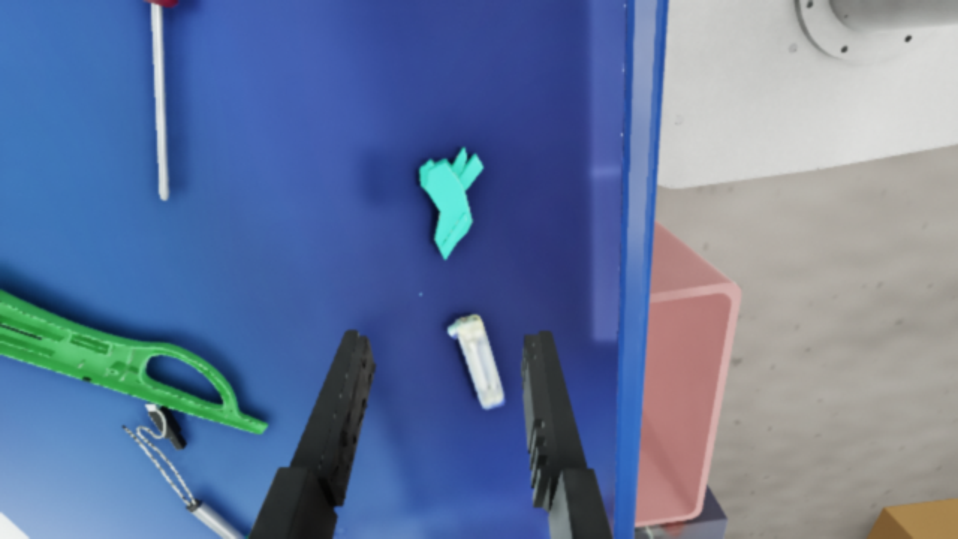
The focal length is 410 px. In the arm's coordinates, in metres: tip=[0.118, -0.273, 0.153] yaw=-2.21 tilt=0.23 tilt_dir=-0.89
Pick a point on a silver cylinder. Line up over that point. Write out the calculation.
Silver cylinder: pixel (195, 509)
Going straight down, the gripper lands at: (450, 236)
Gap right in the picture ≈ -0.169 m
Gap up in the picture ≈ -0.185 m
Picture right, in the arm's axes = (cos(yaw), sin(yaw)) = (cos(-2.21), sin(-2.21)) = (-0.597, -0.803)
Picture up, in the arm's axes = (-sin(yaw), cos(yaw)) = (0.803, -0.597)
Move = gap right × picture right + gap up × picture up = -0.169 × (-0.597, -0.803) + (-0.185) × (0.803, -0.597) = (-0.048, 0.246) m
New position = tip + move = (0.118, -0.273) + (-0.048, 0.246) = (0.070, -0.027) m
Distance to move = √((-0.048)² + 0.246²) = 0.251 m
Lined up before moving (within 0.02 m)? 0.251 ≥ 0.02, so no
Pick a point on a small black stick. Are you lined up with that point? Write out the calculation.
Small black stick: pixel (171, 425)
Going straight down, the gripper lands at: (450, 236)
Gap right in the picture ≈ -0.162 m
Gap up in the picture ≈ -0.114 m
Picture right, in the arm's axes = (cos(yaw), sin(yaw)) = (cos(-2.21), sin(-2.21)) = (-0.597, -0.803)
Picture up, in the arm's axes = (-sin(yaw), cos(yaw)) = (0.803, -0.597)
Move = gap right × picture right + gap up × picture up = -0.162 × (-0.597, -0.803) + (-0.114) × (0.803, -0.597) = (0.005, 0.198) m
New position = tip + move = (0.118, -0.273) + (0.005, 0.198) = (0.123, -0.075) m
Distance to move = √(0.005² + 0.198²) = 0.198 m
Lined up (within 0.02 m)? 0.198 ≥ 0.02, so no
